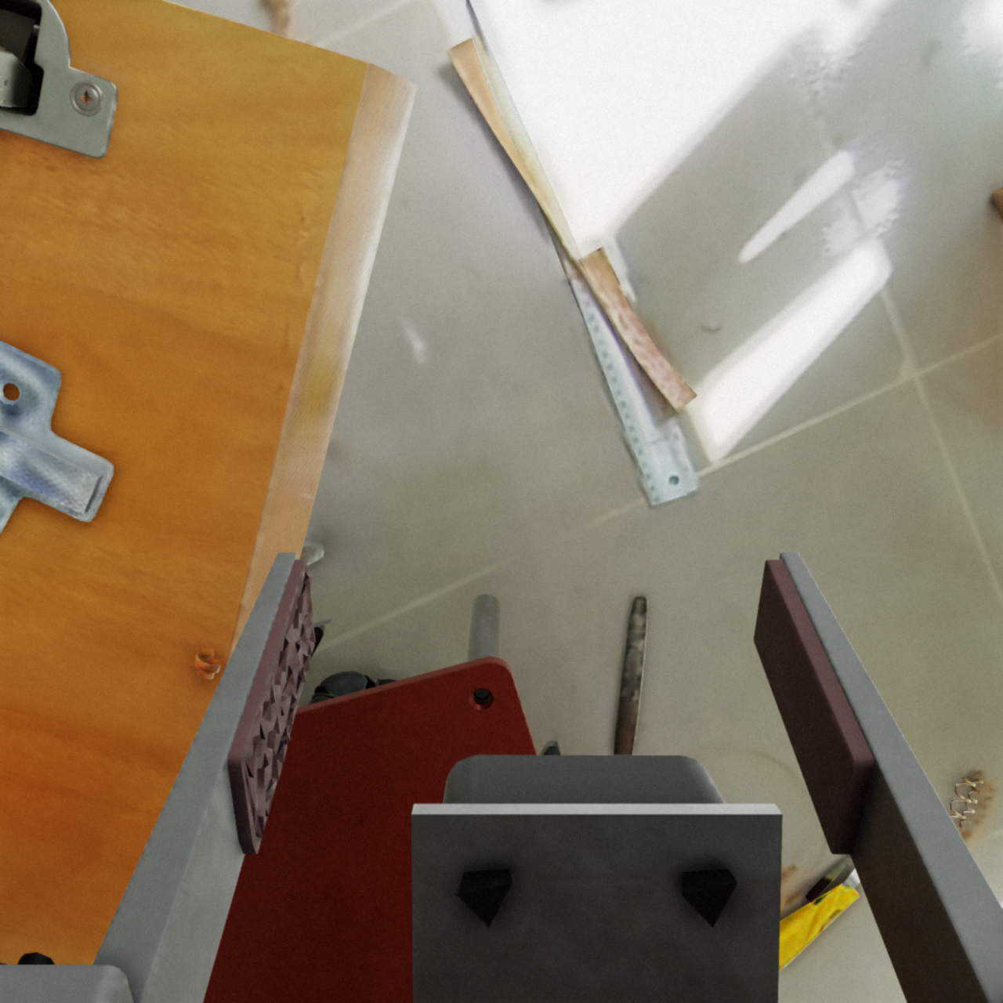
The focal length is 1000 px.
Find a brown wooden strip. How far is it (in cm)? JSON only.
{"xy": [631, 331], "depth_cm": 74.2}
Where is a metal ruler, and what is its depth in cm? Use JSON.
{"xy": [621, 374], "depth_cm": 75.2}
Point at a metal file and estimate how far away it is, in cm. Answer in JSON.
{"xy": [623, 718], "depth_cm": 82.1}
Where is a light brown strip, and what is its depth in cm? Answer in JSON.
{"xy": [466, 71], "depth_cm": 69.8}
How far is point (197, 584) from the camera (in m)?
0.295
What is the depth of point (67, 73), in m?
0.258
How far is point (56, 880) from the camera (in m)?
0.320
